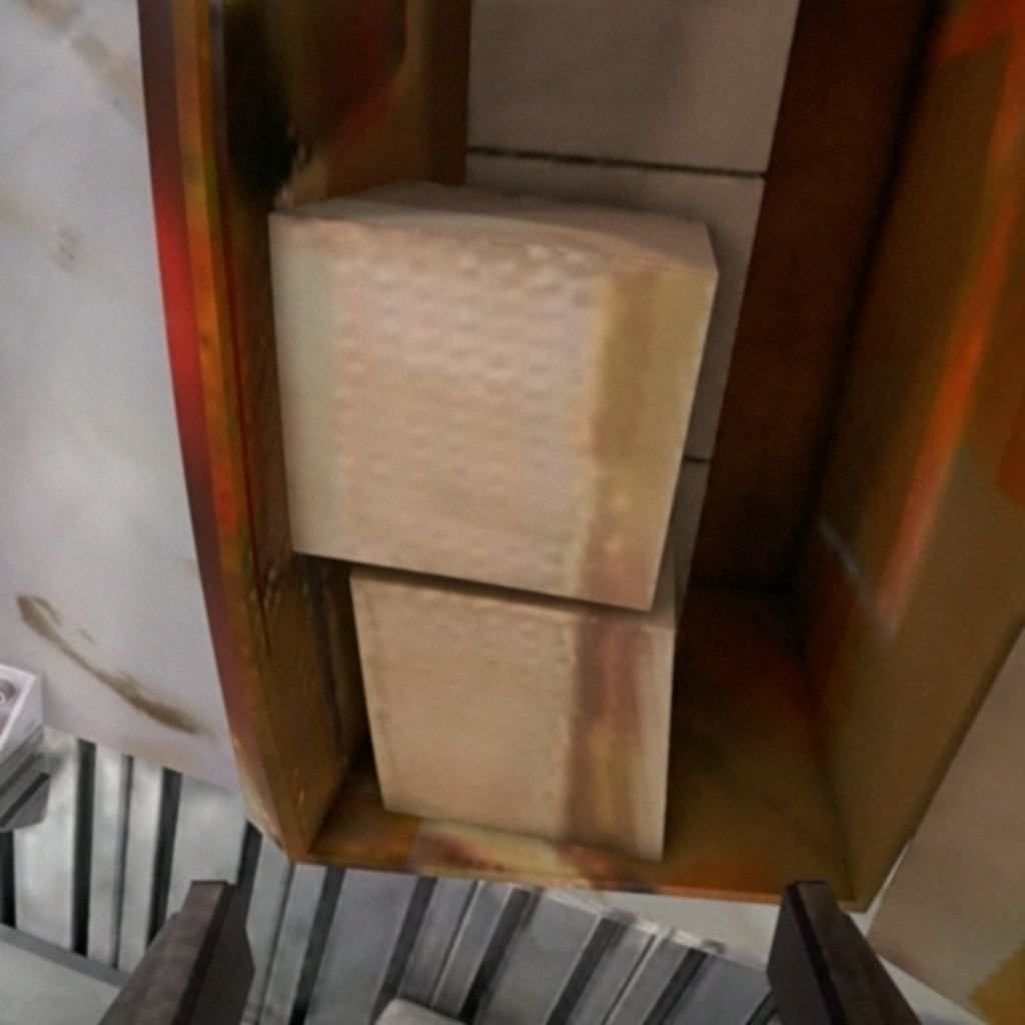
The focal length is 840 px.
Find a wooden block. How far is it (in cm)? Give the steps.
Pixel: (448, 339)
Edge pixels: (276, 347), (689, 417)
Size in the image = sqrt((689 - 276)**2 + (417 - 347)**2) = 419 px
Actual size ~ 6.5 cm
Depth = focal length * actual size / size in the image = 840 * 6.5 / 419 = 13.0 cm
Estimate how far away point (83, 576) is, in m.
0.322
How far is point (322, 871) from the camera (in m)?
0.376
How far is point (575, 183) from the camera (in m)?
0.169
